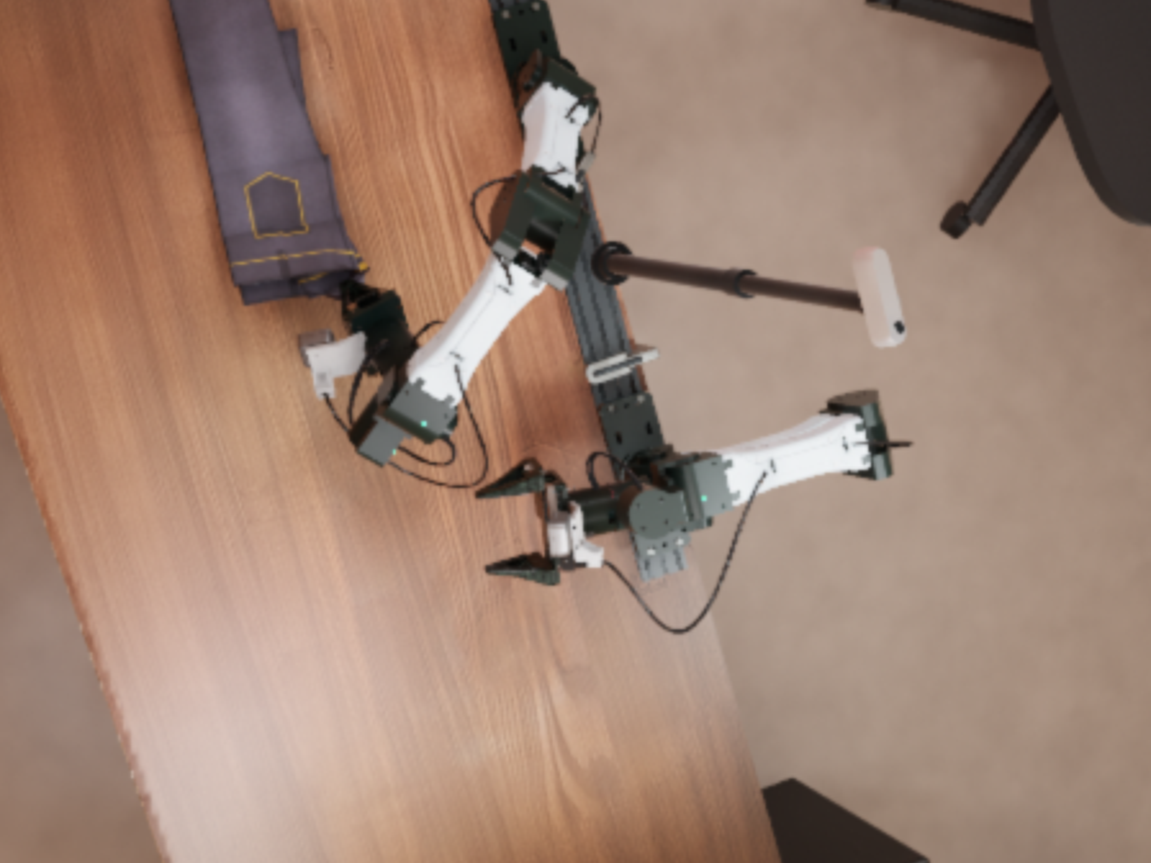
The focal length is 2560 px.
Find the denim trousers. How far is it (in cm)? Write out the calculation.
Position in the image: (232, 83)
Opposite edges: (198, 119), (305, 94)
Apparent size = sqrt((305 - 198)^2 + (119 - 94)^2) = 110 px
Physical size: about 13.1 cm
Depth = focal length * physical size / apparent size = 2560 * 13.1 / 110 = 304.9 cm
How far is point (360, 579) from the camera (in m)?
3.12
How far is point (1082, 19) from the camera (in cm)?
355.2
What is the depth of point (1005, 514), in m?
4.12
